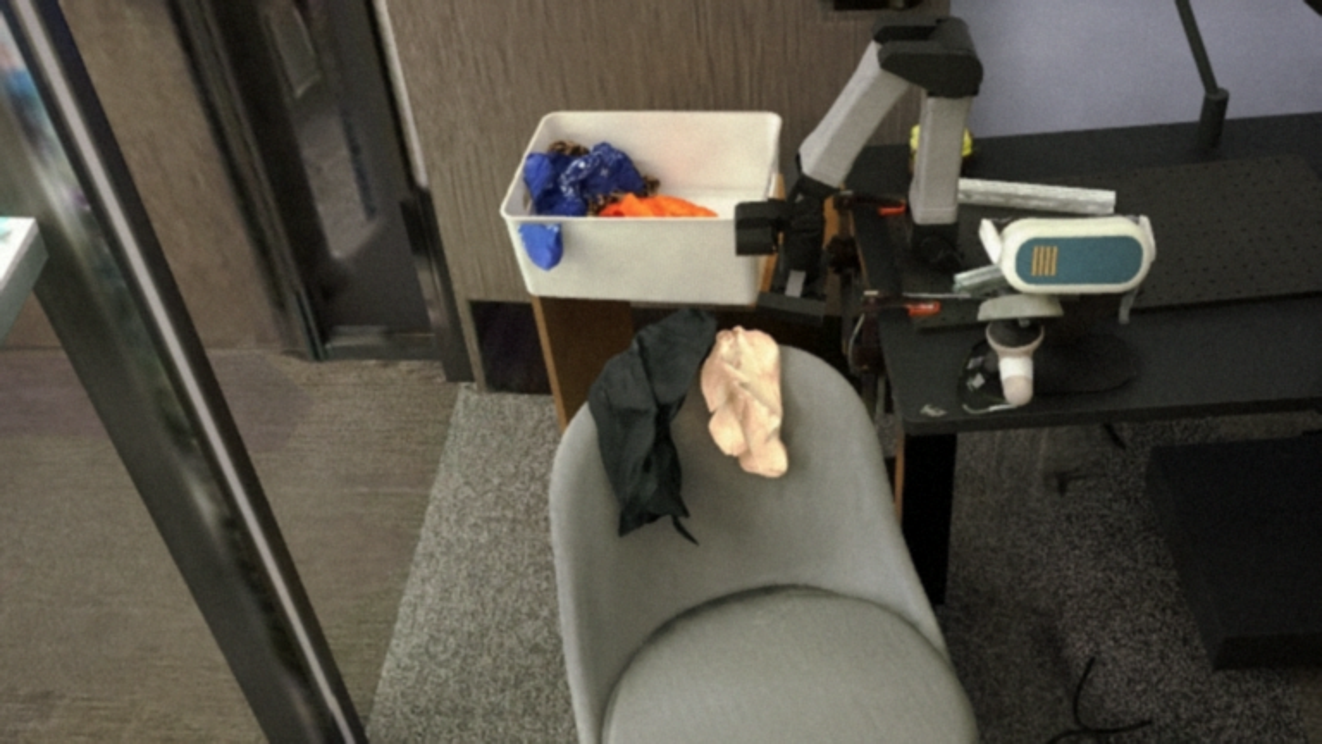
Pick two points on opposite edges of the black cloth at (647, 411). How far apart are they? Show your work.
Physical size ≈ 25.8 cm
Endpoints: (637, 528), (656, 324)
Size in pixels = √((656 − 637)² + (528 − 324)²) = 205 px
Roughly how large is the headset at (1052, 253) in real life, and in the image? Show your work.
Physical size ≈ 18.5 cm
Endpoints: (988, 253), (1155, 253)
Size in pixels = 1155 − 988 = 167 px
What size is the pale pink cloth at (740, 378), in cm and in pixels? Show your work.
Physical size ≈ 18.6 cm
Endpoints: (737, 327), (748, 471)
Size in pixels = √((748 − 737)² + (471 − 327)²) = 144 px
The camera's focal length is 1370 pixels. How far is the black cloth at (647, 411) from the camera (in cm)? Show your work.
Depth = focal length × physical size / size in pixels = 1370 × 25.8 / 205 = 172.4 cm
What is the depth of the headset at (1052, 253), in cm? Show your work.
Depth = focal length × physical size / size in pixels = 1370 × 18.5 / 167 = 151.8 cm
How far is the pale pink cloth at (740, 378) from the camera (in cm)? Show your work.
Depth = focal length × physical size / size in pixels = 1370 × 18.6 / 144 = 177.0 cm
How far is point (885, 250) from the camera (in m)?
1.922
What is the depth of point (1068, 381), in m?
1.685
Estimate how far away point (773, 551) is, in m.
1.862
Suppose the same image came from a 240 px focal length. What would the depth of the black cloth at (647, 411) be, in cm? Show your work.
Depth = focal length × physical size / size in pixels = 240 × 25.8 / 205 = 30.2 cm
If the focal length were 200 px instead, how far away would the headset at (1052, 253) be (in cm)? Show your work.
Depth = focal length × physical size / size in pixels = 200 × 18.5 / 167 = 22.2 cm
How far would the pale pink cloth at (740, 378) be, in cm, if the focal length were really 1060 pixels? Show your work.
Depth = focal length × physical size / size in pixels = 1060 × 18.6 / 144 = 136.9 cm
